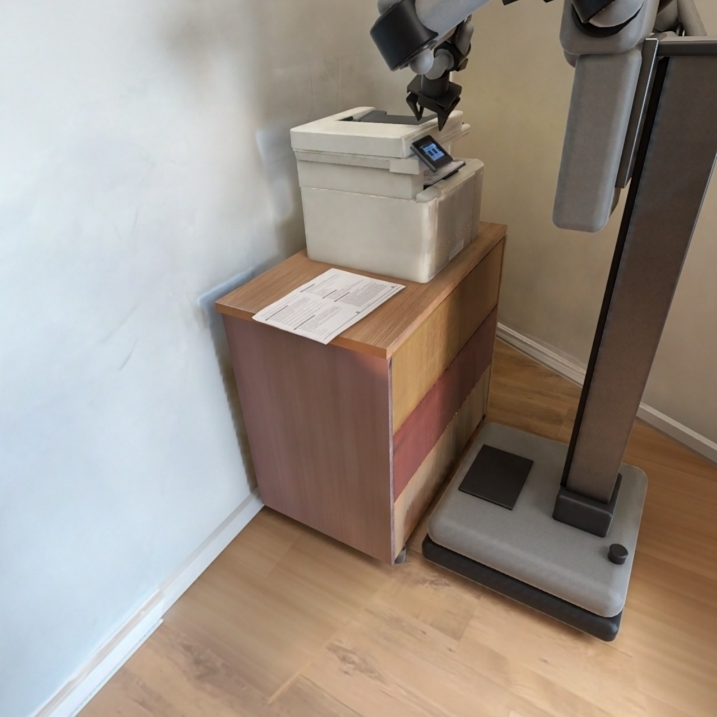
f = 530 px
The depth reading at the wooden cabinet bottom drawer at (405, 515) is 1.39 m.
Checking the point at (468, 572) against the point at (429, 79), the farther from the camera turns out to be the point at (468, 572).
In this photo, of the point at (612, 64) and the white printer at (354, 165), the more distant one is the white printer at (354, 165).
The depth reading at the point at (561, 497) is 1.28 m.
